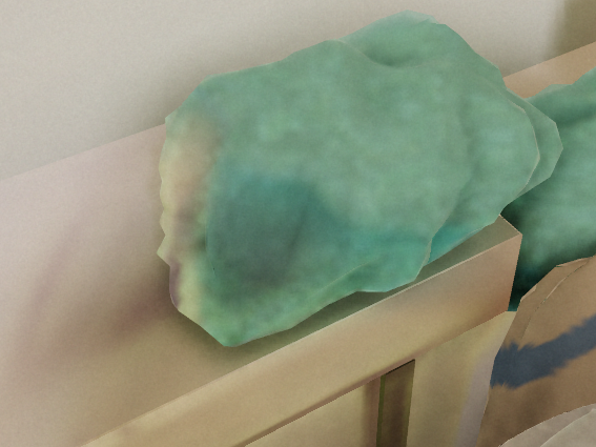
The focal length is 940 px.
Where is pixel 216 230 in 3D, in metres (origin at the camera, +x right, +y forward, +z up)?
(-0.027, 0.307, -0.002)

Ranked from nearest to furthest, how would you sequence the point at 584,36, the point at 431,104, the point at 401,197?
the point at 401,197, the point at 431,104, the point at 584,36

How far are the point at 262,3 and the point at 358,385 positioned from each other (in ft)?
0.556

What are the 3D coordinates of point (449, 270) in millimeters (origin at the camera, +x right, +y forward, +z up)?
(57, 353, -18)

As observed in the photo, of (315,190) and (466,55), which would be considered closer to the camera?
(315,190)

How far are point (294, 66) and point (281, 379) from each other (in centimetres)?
11.1

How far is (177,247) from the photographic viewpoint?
1.082 feet

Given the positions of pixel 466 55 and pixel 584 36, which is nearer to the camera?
pixel 466 55

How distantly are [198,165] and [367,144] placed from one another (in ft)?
0.196

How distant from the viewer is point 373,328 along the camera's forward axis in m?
0.348

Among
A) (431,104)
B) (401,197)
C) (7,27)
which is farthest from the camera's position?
(7,27)

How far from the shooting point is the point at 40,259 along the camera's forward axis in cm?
35.9

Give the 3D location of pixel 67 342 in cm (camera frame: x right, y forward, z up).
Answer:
(-8.0, 32.9, -4.1)

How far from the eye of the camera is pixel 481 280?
1.213 feet

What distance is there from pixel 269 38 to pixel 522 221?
14.0cm

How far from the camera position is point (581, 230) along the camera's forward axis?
1.269ft

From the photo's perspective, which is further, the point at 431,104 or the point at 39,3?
the point at 39,3

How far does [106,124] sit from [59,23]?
0.176 ft

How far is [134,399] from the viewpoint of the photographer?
0.310 metres

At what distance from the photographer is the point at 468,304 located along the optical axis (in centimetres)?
37.5

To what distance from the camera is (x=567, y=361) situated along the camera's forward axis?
0.417 meters

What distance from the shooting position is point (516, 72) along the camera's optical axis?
53.2cm

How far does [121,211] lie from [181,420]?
98 millimetres
